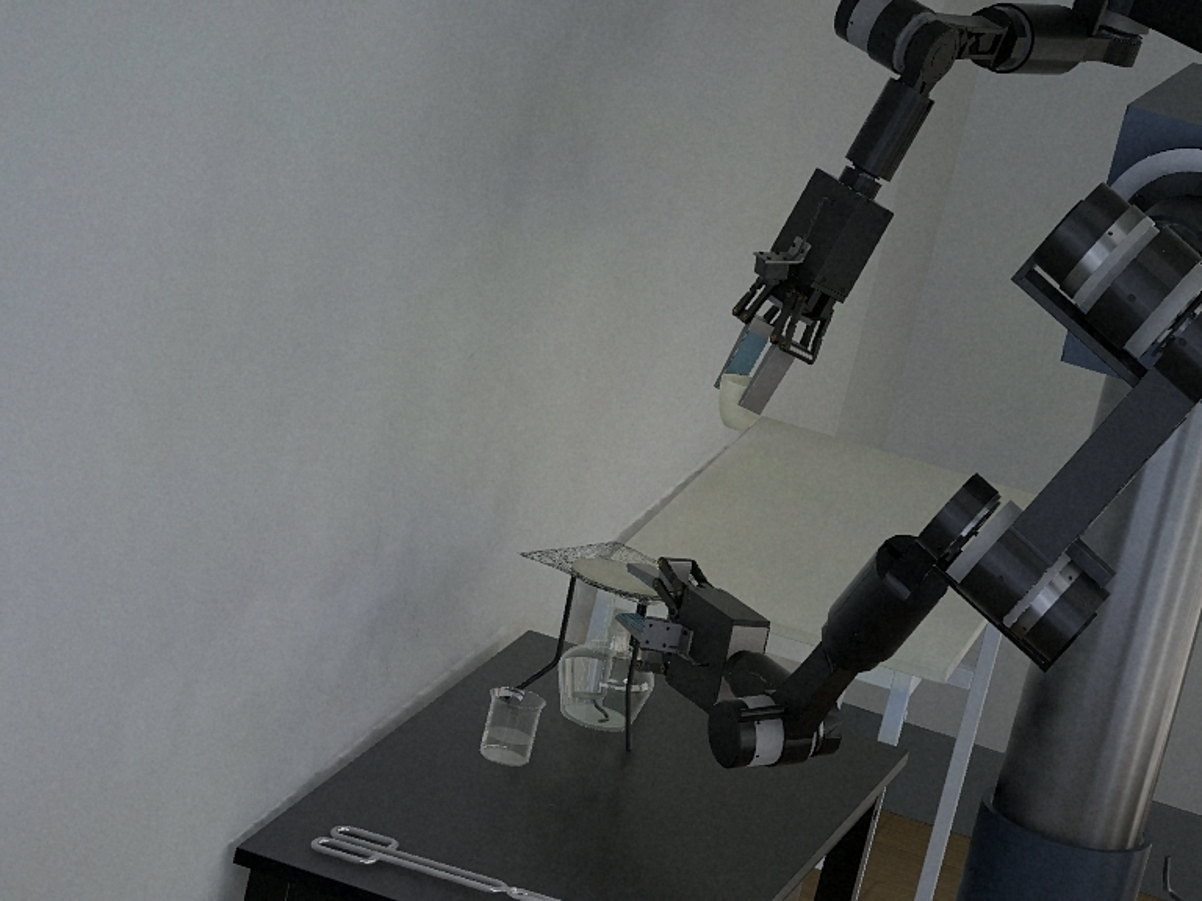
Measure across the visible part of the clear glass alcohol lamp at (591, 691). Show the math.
True size ≈ 7.7 cm
Edges: (587, 727), (597, 646)
Size in pixels = √((597 - 587)² + (727 - 646)²) = 82 px
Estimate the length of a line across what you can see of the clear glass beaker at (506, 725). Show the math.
True size ≈ 4.5 cm
Edges: (487, 722), (535, 730)
Size in pixels = √((535 - 487)² + (730 - 722)²) = 49 px
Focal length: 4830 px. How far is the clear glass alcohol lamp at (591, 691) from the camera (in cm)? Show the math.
Distance from the camera = focal length · true size / size in pixels = 4830 · 7.7 / 82 = 453.5 cm
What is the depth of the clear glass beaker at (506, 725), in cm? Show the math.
Distance from the camera = focal length · true size / size in pixels = 4830 · 4.5 / 49 = 443.6 cm
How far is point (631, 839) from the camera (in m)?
4.32
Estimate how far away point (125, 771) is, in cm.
374.8
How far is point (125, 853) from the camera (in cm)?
381.2
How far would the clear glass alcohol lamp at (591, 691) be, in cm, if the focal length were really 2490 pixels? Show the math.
Distance from the camera = focal length · true size / size in pixels = 2490 · 7.7 / 82 = 233.8 cm
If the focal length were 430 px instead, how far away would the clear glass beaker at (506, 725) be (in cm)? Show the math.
Distance from the camera = focal length · true size / size in pixels = 430 · 4.5 / 49 = 39.5 cm
